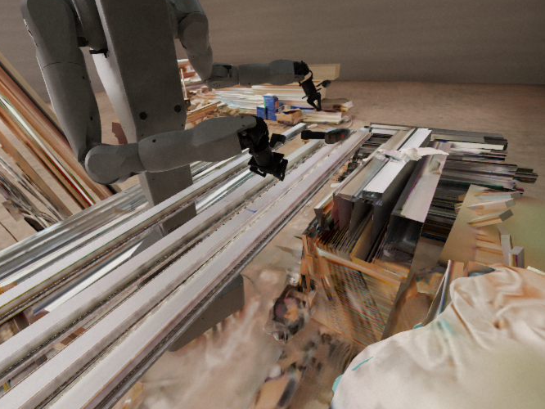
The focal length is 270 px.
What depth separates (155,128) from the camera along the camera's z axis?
0.856m

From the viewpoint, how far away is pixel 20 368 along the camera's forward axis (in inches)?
17.17

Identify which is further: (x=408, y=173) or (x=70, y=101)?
(x=408, y=173)

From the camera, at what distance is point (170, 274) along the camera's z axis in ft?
2.002

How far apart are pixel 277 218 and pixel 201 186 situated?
35.7 cm

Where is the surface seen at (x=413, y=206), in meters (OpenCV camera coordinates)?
(0.557, 0.008, 1.173)

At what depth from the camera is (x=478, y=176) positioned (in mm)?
2082

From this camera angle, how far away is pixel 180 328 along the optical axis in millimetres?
506

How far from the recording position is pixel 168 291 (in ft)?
1.950

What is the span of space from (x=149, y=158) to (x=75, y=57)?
1.141 feet

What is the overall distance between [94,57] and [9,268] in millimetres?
1363

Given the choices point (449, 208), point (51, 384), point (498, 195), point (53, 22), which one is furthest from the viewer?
point (449, 208)

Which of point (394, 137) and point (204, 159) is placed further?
point (394, 137)

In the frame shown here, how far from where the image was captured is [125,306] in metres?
0.532

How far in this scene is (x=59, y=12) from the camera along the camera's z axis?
0.636 m

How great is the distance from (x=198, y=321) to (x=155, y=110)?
3.389 feet

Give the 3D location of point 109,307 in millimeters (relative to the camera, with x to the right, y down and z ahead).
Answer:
(-962, 604, 1445)
